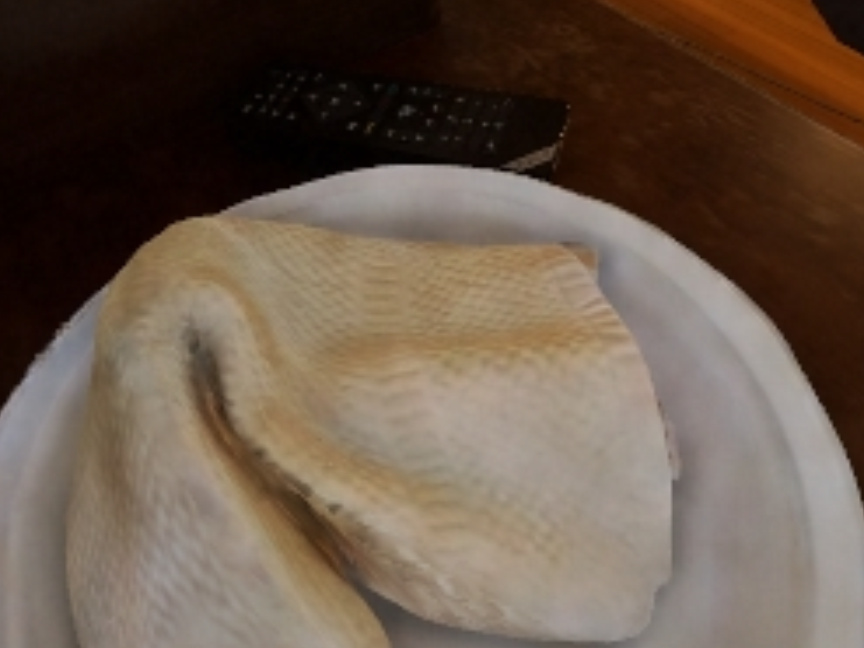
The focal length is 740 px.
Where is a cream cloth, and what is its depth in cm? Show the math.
Pixel: (344, 394)
Edges: (66, 539), (664, 582)
Apparent span = sqrt((664 - 66)^2 + (582 - 539)^2) = 600 px
Actual span: about 16.2 cm
Depth = focal length * actual span / apparent span = 740 * 16.2 / 600 = 20.0 cm
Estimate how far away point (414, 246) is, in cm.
27.7
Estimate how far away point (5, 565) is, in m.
0.207
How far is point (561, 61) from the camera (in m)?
0.409
